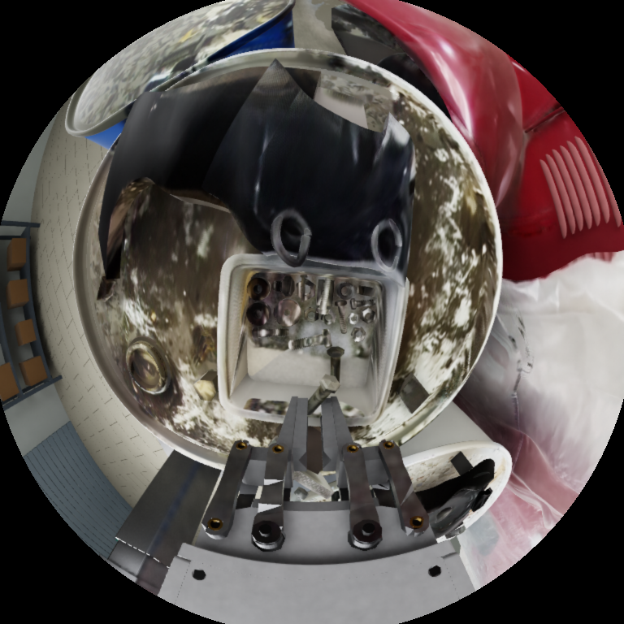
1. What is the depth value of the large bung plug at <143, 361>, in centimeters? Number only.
22.3
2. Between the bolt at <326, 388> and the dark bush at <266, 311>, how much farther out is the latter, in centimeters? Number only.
5.8
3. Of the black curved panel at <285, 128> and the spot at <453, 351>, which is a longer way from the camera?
spot at <453, 351>
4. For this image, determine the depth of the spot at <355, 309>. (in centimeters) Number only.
20.9
